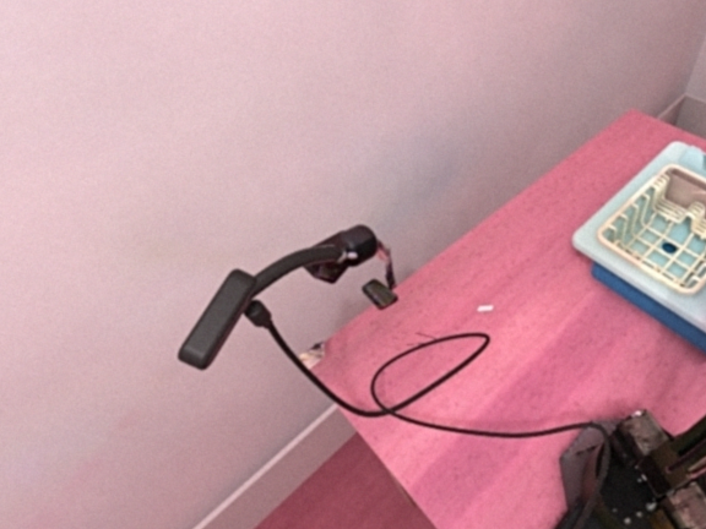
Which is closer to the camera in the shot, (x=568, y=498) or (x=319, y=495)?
(x=568, y=498)

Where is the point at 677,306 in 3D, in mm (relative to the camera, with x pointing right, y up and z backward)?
(388, -51, -503)

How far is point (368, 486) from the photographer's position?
4.164ft

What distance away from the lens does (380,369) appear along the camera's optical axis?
61.3 cm

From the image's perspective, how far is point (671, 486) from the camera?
35.8cm

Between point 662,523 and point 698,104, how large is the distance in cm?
179.9

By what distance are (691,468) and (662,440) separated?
54mm

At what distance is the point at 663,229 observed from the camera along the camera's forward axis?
626 millimetres

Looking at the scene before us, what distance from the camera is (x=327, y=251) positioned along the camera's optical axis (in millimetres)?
459

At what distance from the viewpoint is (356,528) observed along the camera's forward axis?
4.015 feet

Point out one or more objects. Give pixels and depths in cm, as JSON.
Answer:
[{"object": "rack", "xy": [689, 195], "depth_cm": 59.6}]

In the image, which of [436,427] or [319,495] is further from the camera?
[319,495]

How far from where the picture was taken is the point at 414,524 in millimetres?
1191

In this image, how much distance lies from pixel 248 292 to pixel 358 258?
0.118 meters

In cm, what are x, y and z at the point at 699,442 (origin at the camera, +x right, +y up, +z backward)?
(26.1, -13.5, -32.3)

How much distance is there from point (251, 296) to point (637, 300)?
0.493 meters

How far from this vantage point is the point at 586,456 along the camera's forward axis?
50.0cm
